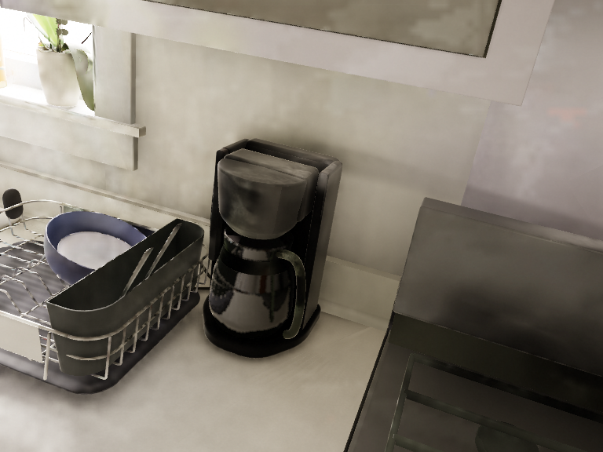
| the spot at pixel (596, 372) z-depth | 750 mm |
| nearest to cam (the potted orchid at (67, 75)|the coffee maker at (261, 293)) | the coffee maker |
| nearest pick (the spot at pixel (107, 256), the dish rack at (27, 339)) | the dish rack at (27, 339) |
